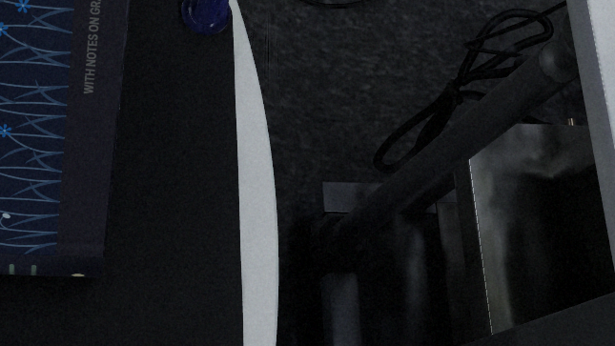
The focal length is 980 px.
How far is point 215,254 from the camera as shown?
1.991 feet

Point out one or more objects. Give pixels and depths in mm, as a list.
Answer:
- blue clamp (211, 17): 640 mm

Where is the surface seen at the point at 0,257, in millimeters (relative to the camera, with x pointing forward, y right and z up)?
(527, -167, -46)

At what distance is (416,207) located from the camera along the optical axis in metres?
1.35

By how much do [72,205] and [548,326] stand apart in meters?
0.50

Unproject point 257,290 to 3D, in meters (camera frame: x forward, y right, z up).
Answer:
(0.610, -0.031, -0.072)

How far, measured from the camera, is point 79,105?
1.613 feet

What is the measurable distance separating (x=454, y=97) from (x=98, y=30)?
821mm

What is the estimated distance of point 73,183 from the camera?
51.1cm

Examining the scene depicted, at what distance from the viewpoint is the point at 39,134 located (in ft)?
1.62

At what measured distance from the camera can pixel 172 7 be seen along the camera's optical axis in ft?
2.13

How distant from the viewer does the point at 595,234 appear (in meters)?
1.13

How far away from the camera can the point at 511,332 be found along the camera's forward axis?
36.76 inches

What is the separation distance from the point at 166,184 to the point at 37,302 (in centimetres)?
10.6
